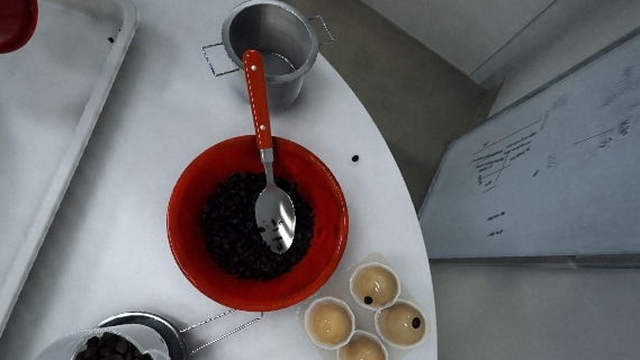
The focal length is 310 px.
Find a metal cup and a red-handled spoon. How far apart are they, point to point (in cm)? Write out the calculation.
Metal cup: pixel (273, 26), depth ≈ 34.1 cm
Red-handled spoon: pixel (275, 197), depth ≈ 31.3 cm
Gap in the image plane ≈ 19.1 cm
Depth gap = 34.1 − 31.3 = 2.8 cm
Distance = √(gap in the image plane² + depth gap²) = √(19.1² + 2.8²) = 19.3 cm
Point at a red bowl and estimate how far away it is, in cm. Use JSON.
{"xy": [327, 260], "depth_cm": 29.0}
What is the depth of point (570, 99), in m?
0.742
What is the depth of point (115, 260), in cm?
30.0
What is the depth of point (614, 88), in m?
0.636
